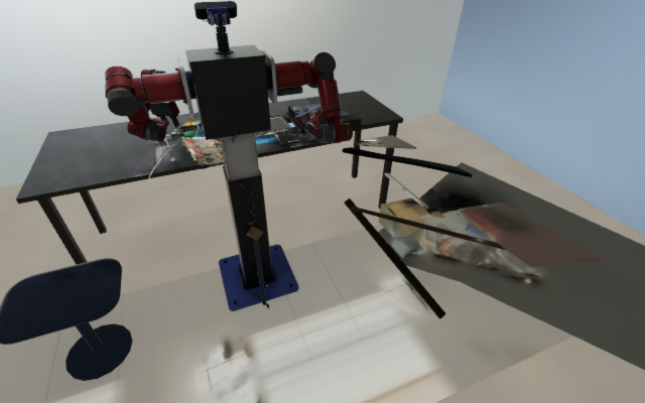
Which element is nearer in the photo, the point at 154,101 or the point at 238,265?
the point at 154,101

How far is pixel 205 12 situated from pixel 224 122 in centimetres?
40.8

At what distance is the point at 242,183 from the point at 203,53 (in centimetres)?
58.4

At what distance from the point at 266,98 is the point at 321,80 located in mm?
249

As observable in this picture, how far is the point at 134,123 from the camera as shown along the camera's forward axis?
1.521 meters

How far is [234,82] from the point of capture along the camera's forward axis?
1370mm

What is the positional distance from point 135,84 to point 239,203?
26.62 inches

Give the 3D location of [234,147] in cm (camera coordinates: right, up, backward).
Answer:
(-39.4, 24.1, -154.7)

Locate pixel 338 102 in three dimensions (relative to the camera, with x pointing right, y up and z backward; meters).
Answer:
(0.067, 0.424, -1.480)

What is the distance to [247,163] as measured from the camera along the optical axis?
1618 mm

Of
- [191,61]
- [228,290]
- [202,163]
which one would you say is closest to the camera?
[191,61]

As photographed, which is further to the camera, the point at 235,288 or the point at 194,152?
the point at 235,288

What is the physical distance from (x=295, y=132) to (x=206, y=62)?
2.720 feet

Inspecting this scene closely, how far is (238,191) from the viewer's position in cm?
167.6

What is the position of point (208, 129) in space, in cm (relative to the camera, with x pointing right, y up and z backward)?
(-47.4, 29.9, -143.7)

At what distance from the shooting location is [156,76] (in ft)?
4.346

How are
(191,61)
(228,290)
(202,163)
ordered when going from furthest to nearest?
(228,290)
(202,163)
(191,61)

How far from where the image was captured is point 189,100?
1.344m

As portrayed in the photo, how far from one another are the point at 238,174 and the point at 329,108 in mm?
529

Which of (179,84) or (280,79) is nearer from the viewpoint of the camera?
(179,84)

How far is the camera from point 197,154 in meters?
1.759

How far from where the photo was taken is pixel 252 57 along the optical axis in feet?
4.412

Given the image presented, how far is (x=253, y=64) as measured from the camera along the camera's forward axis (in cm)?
136.1
